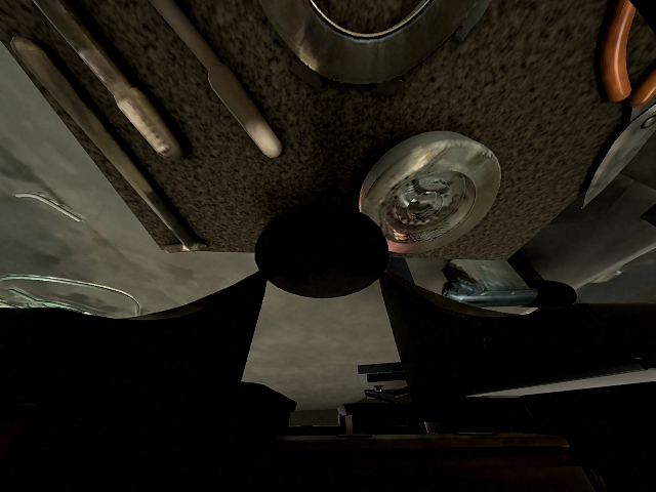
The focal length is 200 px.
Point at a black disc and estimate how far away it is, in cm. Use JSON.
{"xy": [310, 237], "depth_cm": 11.5}
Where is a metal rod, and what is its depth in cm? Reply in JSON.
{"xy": [80, 27], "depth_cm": 9.0}
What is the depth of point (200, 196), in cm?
16.7
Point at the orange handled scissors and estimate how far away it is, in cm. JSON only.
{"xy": [636, 124], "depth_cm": 12.9}
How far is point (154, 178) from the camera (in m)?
0.154
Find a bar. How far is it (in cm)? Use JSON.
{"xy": [93, 124], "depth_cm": 11.9}
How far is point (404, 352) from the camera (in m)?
0.111
